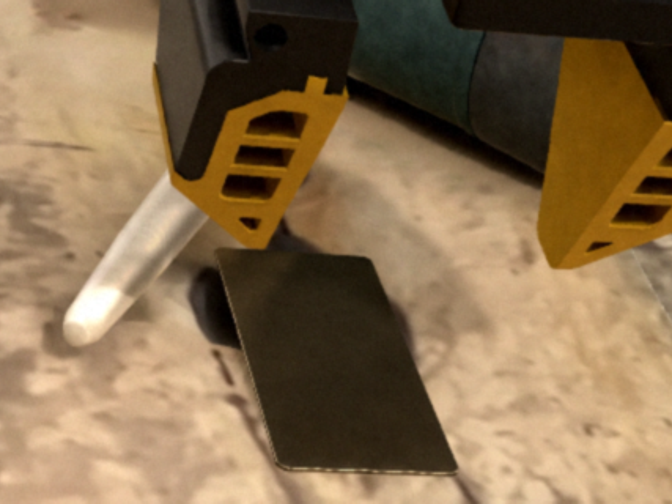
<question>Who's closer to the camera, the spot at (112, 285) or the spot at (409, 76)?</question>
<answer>spot at (112, 285)</answer>
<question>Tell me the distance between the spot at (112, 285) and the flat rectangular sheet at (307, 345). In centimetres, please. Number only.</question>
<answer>4.8</answer>
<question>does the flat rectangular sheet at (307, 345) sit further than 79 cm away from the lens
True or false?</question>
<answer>False.</answer>
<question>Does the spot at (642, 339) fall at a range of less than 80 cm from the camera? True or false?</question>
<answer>True.</answer>
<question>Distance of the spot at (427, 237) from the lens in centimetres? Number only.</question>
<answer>51.2</answer>
